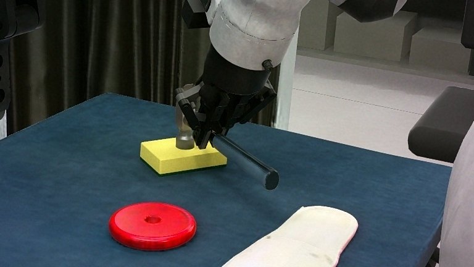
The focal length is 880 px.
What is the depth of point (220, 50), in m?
0.944
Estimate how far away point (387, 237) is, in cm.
99.6
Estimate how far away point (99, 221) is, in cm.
99.2
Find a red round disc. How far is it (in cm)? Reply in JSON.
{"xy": [153, 233], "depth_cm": 93.8}
